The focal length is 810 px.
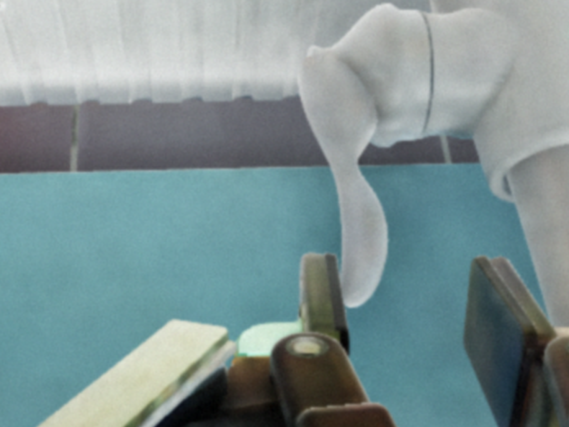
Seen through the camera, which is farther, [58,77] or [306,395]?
[58,77]

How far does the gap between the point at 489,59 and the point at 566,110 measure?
0.023 metres

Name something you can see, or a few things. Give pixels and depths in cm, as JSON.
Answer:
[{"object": "tap lever", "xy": [352, 115], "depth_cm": 20.2}]

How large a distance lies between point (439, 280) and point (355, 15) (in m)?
0.091

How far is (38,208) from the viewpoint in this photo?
0.230 m

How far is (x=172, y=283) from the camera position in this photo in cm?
21.9

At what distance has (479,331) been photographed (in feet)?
0.535

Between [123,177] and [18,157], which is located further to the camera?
[18,157]

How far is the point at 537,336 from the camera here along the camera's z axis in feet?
0.445

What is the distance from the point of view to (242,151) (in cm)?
28.4

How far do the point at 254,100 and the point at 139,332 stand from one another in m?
0.115

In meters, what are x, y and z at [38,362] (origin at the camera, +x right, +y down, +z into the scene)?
(-0.063, 0.038, 0.203)

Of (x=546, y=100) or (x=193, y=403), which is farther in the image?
(x=546, y=100)

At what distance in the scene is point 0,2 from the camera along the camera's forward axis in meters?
0.242

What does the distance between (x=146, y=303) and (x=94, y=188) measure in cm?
4.2

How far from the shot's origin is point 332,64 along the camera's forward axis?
0.208 metres

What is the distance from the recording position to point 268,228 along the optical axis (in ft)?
0.761

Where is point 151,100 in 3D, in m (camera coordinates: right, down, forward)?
(-0.048, -0.041, 0.291)
